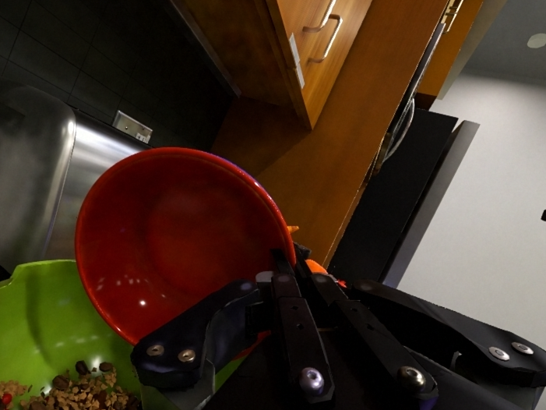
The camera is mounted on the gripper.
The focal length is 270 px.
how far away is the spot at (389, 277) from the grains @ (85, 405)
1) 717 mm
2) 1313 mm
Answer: 2) 1313 mm
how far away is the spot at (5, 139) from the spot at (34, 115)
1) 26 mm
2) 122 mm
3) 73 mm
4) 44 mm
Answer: 4) 44 mm
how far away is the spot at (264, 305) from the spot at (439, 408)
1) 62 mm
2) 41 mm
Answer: 1) 62 mm
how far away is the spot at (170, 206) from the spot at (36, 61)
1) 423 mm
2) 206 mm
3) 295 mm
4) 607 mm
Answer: 1) 423 mm
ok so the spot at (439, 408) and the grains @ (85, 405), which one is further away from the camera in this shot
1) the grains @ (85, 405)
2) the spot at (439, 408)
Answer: 1) the grains @ (85, 405)
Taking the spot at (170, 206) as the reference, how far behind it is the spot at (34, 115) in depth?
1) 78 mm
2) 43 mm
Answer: 2) 43 mm
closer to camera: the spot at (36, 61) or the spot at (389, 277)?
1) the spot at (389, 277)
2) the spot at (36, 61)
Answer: 2) the spot at (36, 61)
